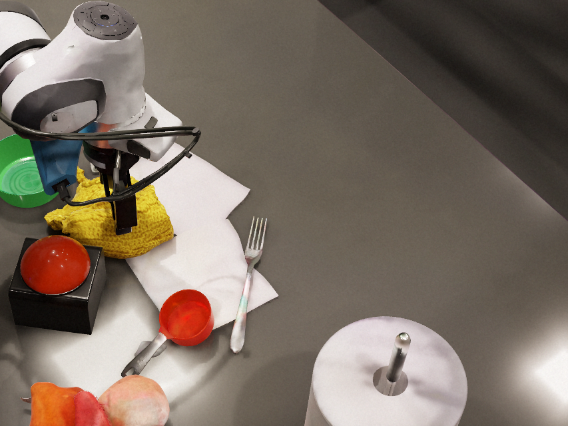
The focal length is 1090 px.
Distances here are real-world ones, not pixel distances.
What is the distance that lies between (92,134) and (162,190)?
1.343 ft

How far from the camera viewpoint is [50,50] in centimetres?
120.8

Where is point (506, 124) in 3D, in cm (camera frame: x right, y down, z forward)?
(61.3, -24.5, 300.5)

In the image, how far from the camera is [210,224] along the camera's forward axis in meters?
1.578

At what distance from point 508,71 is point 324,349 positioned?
208.9cm

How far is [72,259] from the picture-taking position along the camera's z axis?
139.6 cm

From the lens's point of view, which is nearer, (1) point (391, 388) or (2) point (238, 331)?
(1) point (391, 388)

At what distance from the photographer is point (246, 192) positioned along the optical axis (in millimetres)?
1620

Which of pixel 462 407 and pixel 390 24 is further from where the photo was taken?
pixel 390 24

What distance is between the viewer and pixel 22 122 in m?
1.209

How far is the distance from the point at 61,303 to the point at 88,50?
14.25 inches

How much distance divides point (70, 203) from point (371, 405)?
424 millimetres

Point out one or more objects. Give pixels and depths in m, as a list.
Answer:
- paper towel holder [401, 343]: 1.113 m
- push button box [45, 280]: 1.385 m
- fork [238, 335]: 1.465 m
- red measuring cup [192, 314]: 1.469 m

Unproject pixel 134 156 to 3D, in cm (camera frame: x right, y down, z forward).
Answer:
(-19.0, -7.2, 138.9)

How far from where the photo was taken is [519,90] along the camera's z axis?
10.136 feet

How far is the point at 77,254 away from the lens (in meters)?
1.405

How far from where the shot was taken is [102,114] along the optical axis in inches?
50.60

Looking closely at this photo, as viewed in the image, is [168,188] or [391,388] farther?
[168,188]
